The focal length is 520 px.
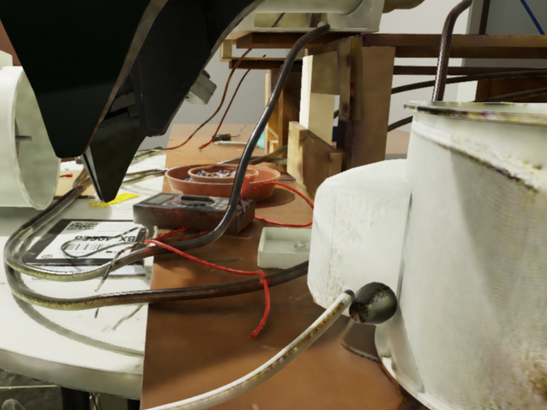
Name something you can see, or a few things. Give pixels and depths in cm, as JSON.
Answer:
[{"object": "thick black cables", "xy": [210, 289], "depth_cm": 36.9}]

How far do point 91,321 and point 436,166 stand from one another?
11.63 inches

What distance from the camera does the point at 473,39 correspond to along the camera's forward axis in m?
0.558

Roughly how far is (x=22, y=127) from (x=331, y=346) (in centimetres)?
70.7

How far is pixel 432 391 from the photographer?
0.895ft

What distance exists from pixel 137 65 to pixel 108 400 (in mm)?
1454

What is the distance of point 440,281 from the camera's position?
0.875 feet

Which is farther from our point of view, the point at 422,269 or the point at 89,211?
the point at 89,211

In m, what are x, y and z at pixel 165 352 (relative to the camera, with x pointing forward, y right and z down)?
(0.312, -0.067, 0.091)

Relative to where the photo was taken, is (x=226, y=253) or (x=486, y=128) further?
(x=226, y=253)

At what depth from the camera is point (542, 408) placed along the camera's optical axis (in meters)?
0.235

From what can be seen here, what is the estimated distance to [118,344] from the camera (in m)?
0.380

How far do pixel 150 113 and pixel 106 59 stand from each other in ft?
0.342

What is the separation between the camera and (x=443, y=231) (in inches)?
10.41

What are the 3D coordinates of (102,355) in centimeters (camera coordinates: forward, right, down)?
(36.4, -12.5, 11.0)

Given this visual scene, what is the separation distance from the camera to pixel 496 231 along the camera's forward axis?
241 mm

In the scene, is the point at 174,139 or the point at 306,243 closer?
the point at 306,243

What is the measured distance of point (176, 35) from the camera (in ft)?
0.936
